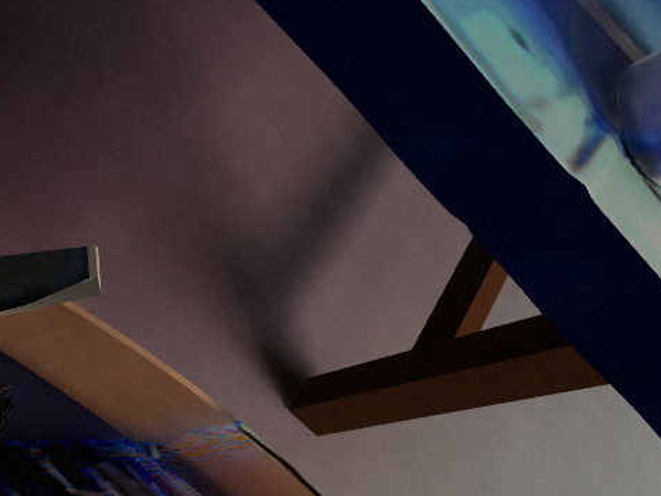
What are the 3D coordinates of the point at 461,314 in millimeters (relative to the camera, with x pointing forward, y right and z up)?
(857, 123, -63)

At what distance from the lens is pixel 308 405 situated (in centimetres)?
92.7

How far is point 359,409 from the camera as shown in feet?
2.896

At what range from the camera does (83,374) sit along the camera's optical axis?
2.334 feet

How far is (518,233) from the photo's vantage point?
1.112 ft

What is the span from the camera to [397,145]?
336mm

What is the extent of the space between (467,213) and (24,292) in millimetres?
217

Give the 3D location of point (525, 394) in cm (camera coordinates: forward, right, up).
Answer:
(73.3, 15.8, -11.9)

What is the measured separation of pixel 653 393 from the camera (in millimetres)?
371

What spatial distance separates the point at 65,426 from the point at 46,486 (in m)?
0.052

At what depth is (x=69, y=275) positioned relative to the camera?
15.3 cm

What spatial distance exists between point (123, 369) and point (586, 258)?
1.453 feet

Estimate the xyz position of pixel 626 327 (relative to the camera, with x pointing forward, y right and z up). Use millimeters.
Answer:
(350, 113, -30)

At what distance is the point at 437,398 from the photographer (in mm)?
800

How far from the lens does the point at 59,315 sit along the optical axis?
2.141ft

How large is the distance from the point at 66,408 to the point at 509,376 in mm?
364

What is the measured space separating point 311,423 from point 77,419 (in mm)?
287
